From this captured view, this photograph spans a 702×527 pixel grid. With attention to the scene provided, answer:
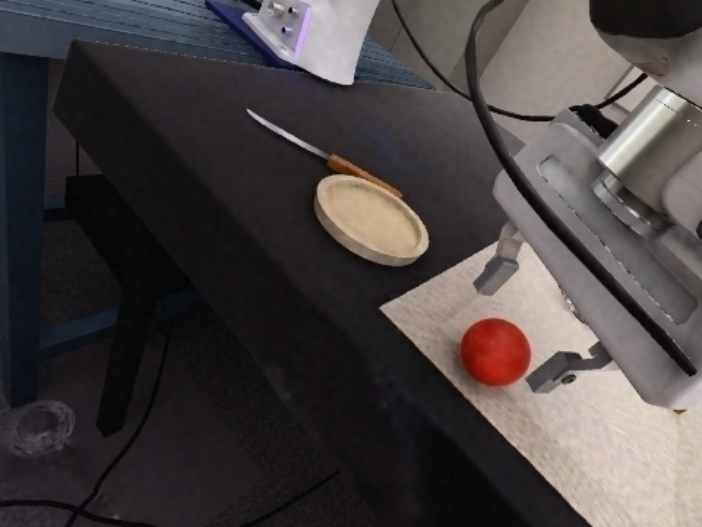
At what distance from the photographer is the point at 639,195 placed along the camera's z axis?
216 mm

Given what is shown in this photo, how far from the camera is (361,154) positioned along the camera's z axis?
1.877 feet

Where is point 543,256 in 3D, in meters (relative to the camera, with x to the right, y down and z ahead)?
(0.133, -0.005, 0.289)

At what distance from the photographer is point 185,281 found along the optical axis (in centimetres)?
106.5

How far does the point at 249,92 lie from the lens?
55.1 cm

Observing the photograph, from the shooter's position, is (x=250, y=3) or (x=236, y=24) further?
(x=250, y=3)

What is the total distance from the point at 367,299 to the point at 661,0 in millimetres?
262

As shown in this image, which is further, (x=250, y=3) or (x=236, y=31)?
(x=250, y=3)

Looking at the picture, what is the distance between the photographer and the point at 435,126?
83.9cm

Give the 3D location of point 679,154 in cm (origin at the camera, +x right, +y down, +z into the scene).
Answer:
(16.1, -5.3, 20.2)

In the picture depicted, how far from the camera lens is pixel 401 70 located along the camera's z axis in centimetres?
110.6

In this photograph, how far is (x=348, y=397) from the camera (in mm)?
319

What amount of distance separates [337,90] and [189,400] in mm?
830

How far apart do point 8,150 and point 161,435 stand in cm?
70.4

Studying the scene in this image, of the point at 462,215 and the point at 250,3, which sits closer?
the point at 462,215

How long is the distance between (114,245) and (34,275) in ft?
0.940

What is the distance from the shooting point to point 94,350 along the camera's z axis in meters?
1.077

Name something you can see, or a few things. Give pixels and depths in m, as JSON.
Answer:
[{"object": "red tomato", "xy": [487, 357], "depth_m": 0.308}, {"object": "beige round plate", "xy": [357, 202], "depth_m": 0.451}, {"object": "knife", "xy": [350, 170], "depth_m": 0.494}]
